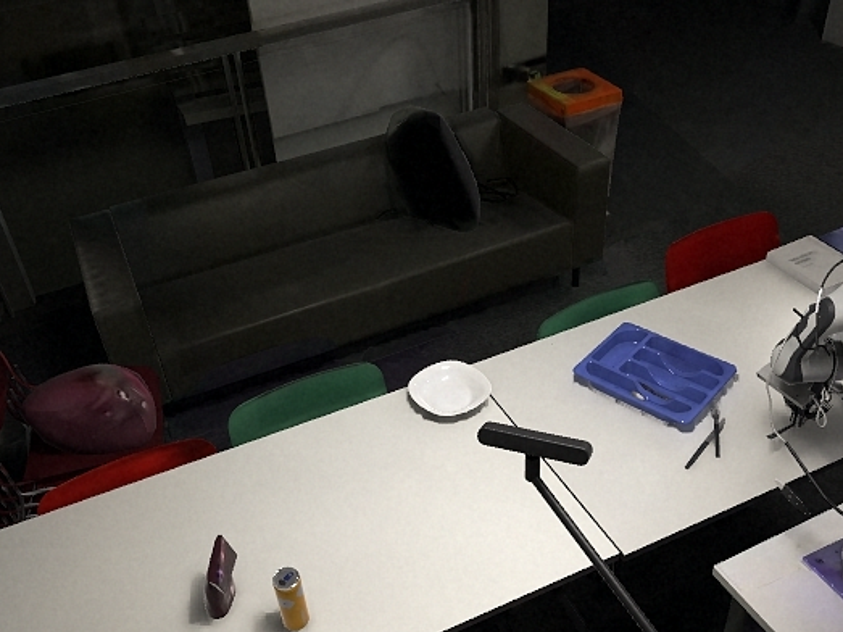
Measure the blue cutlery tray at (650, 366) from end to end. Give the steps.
True size ≈ 34.3 cm
Edge pixels: (593, 349), (712, 398)
Size in pixels = √((712 - 593)² + (398 - 349)²) = 129 px
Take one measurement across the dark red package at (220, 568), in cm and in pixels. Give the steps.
True size ≈ 17.9 cm
Edge pixels: (218, 618), (222, 535)
Size in pixels = √((222 - 218)² + (618 - 535)²) = 83 px
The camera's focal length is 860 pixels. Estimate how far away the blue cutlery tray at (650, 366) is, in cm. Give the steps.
Distance = focal length · true size / size in pixels = 860 · 34.3 / 129 = 228.7 cm
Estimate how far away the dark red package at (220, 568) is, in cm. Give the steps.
Distance = focal length · true size / size in pixels = 860 · 17.9 / 83 = 185.5 cm
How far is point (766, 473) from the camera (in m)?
2.060
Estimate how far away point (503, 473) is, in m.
2.138
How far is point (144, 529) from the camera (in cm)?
210.0
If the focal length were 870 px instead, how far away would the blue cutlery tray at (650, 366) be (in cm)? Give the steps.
Distance = focal length · true size / size in pixels = 870 · 34.3 / 129 = 231.3 cm
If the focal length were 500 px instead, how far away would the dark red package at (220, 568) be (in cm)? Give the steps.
Distance = focal length · true size / size in pixels = 500 · 17.9 / 83 = 107.8 cm
